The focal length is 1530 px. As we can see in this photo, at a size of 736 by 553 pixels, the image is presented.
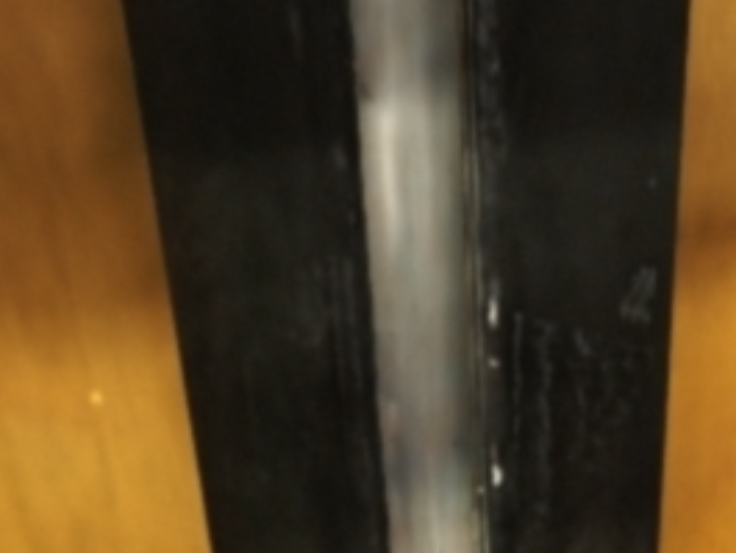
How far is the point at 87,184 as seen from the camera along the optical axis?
0.862 feet

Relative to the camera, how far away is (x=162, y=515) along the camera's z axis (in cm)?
31.2

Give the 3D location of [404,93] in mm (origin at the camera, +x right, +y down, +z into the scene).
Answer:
(5, -24, 198)

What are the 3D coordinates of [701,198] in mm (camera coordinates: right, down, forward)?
(58, -14, 265)

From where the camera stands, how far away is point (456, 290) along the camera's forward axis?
218mm

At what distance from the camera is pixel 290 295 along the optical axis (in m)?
0.206

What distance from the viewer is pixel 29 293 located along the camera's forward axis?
277 millimetres

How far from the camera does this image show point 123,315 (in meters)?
0.281

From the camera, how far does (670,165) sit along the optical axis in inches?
7.59

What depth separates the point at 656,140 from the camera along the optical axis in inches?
7.49

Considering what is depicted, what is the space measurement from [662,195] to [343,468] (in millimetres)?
63

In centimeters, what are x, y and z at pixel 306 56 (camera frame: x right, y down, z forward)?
(-0.7, -2.7, 18.3)

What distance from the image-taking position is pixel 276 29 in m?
0.181

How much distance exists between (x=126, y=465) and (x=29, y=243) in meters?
0.056
